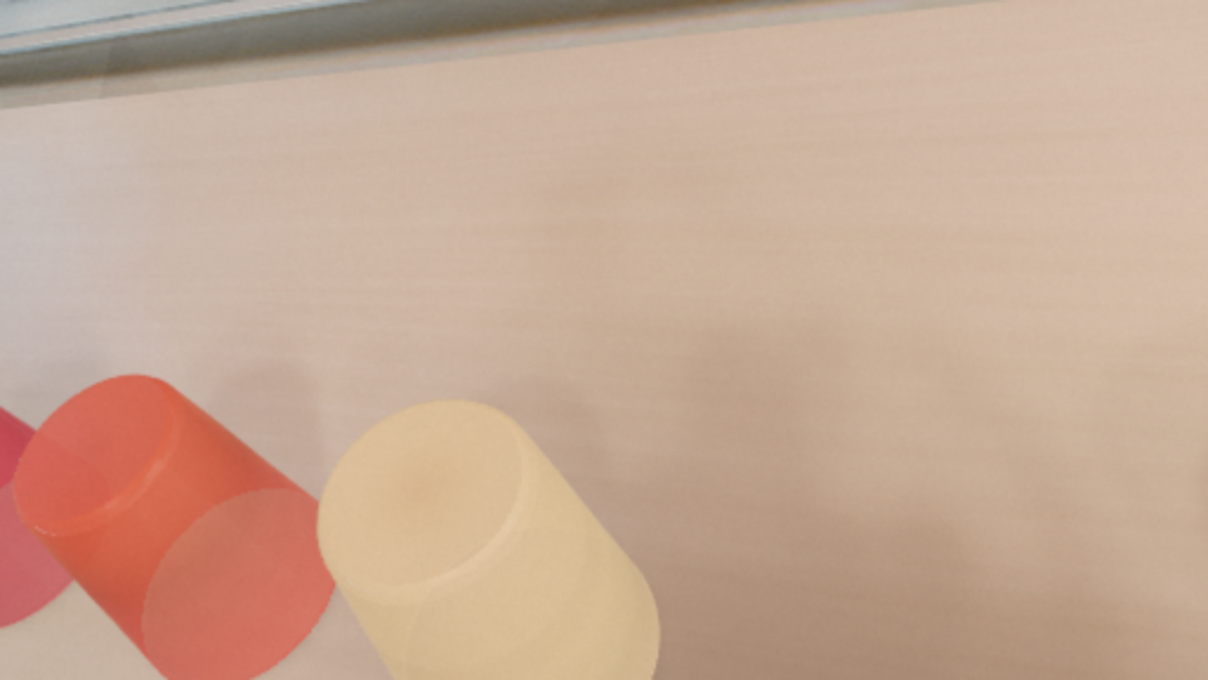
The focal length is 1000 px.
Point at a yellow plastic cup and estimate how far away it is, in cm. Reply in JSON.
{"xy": [501, 530], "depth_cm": 21.7}
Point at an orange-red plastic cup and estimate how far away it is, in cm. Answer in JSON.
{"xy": [133, 480], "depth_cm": 27.0}
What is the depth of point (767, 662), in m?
0.264
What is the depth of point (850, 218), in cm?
34.7
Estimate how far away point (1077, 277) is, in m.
0.301
